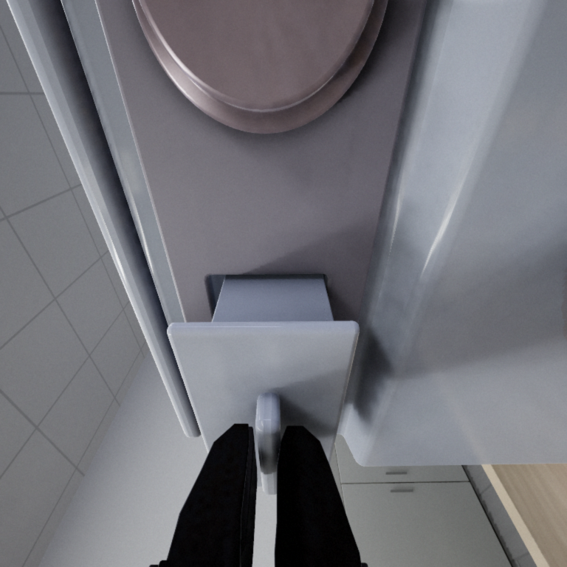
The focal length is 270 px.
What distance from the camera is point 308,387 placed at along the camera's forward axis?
0.081 meters

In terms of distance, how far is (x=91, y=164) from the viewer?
0.242 feet

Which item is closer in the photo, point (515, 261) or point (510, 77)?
point (510, 77)

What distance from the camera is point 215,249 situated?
88mm

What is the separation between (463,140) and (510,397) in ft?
0.358

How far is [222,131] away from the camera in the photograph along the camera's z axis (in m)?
0.069

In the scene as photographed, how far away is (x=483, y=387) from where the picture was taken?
10.8cm

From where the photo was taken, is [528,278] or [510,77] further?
[528,278]

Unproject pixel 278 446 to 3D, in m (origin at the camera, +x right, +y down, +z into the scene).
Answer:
(-0.001, 0.048, 0.081)

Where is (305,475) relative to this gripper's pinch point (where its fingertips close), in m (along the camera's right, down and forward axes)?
(0.011, -0.004, -0.023)

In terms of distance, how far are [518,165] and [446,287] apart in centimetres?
3.4

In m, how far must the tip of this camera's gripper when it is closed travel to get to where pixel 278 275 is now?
0.057

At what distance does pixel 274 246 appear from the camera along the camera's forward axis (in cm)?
8.8

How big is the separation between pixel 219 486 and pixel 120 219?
0.261 ft

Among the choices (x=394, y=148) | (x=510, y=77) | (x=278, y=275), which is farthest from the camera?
(x=278, y=275)

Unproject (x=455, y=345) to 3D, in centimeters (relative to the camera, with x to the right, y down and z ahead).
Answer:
(6.0, 2.2, 9.4)

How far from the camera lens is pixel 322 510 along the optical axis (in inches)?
2.47

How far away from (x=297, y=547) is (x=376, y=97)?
0.334 ft

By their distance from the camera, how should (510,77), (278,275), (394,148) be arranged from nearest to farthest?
1. (510,77)
2. (394,148)
3. (278,275)

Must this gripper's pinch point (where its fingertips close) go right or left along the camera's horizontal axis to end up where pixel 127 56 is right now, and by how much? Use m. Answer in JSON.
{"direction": "left", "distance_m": 0.030}

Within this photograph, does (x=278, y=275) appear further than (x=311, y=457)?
Yes

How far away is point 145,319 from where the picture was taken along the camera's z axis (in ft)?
0.347

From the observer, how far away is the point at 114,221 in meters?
0.083

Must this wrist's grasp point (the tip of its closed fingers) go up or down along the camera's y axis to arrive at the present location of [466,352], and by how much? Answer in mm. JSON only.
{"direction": "up", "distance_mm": 29}

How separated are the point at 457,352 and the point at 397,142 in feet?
0.241

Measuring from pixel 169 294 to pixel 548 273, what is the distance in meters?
0.121

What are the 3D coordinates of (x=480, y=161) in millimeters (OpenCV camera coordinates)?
(44, -27, 60)
